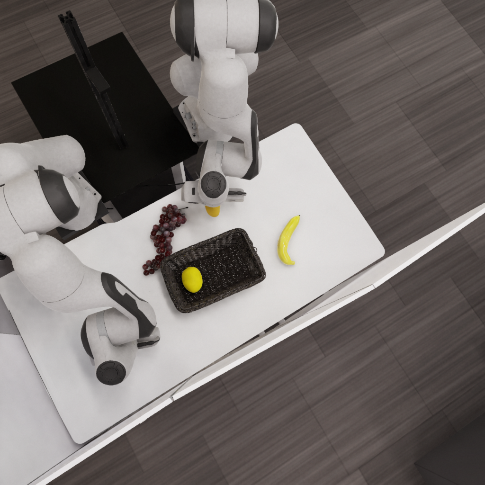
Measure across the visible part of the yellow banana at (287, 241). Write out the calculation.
Actual span ≈ 15.3 cm
Edges: (285, 263), (289, 220)
Span in the image = √((289 - 285)² + (263 - 220)²) = 43 px
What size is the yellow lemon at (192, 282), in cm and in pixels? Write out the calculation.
Actual span ≈ 8.1 cm
Edges: (192, 267), (192, 292)
Span in the image = 292 - 267 = 25 px
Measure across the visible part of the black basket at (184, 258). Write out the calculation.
Actual span ≈ 30.4 cm
Edges: (167, 289), (257, 251)
Span in the image = √((257 - 167)² + (289 - 251)²) = 98 px
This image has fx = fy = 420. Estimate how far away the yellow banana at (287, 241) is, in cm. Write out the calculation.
Depth = focal length · actual span / span in the image = 420 · 15.3 / 43 = 149.4 cm
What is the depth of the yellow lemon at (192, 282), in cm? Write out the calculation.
Depth = focal length · actual span / span in the image = 420 · 8.1 / 25 = 136.1 cm
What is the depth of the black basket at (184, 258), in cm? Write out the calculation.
Depth = focal length · actual span / span in the image = 420 · 30.4 / 98 = 130.3 cm
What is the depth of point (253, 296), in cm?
140.9
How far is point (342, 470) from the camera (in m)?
1.976
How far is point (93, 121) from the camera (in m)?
1.525
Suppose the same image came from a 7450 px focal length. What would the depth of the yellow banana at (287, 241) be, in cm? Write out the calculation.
Depth = focal length · actual span / span in the image = 7450 · 15.3 / 43 = 2650.8 cm
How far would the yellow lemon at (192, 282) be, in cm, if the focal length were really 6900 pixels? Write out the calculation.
Depth = focal length · actual span / span in the image = 6900 · 8.1 / 25 = 2235.6 cm
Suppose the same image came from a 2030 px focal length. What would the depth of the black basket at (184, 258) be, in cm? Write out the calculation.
Depth = focal length · actual span / span in the image = 2030 · 30.4 / 98 = 629.7 cm
